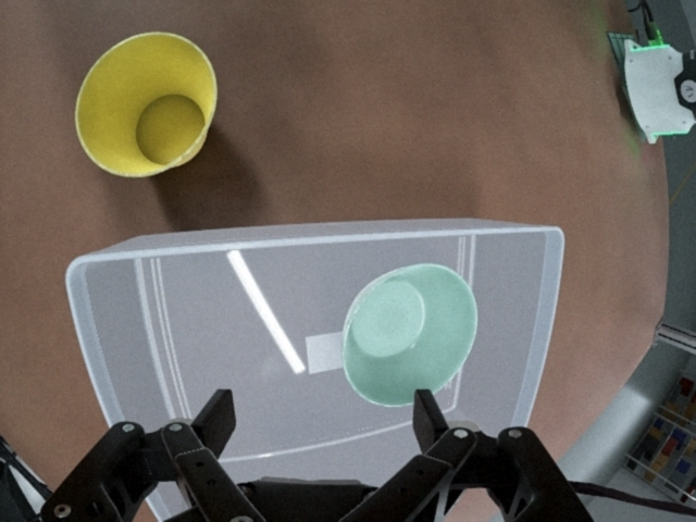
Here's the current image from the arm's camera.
- Between the point at (126, 111) and the light green bowl seen at (401, 324), which is nearer the lens?
= point at (126, 111)
- So how far away from us is the point at (571, 310) in this picture? (in centimetres) Digits only.
= 40.7
- depth of the point at (493, 74)
(in centimetres) Digits only.
= 28.7
